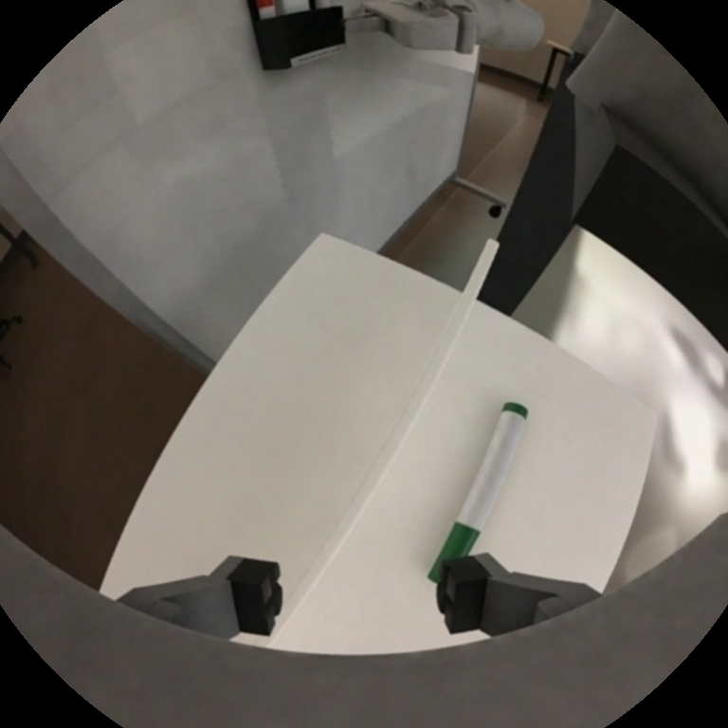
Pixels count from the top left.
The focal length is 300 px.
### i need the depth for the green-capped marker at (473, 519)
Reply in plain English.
Depth: 6.3 in.

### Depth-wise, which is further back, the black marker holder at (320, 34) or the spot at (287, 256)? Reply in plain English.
The spot at (287, 256) is more distant.

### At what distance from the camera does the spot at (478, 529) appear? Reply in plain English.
Roughly 6.3 in from the viewpoint.

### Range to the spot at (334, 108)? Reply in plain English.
Somewhere near 14.6 in.

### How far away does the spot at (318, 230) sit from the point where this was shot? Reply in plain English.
Approximately 22.4 in.

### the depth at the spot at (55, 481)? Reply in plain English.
It's roughly 30.8 in from the lens.

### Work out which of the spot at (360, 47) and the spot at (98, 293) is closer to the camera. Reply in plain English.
the spot at (98, 293)

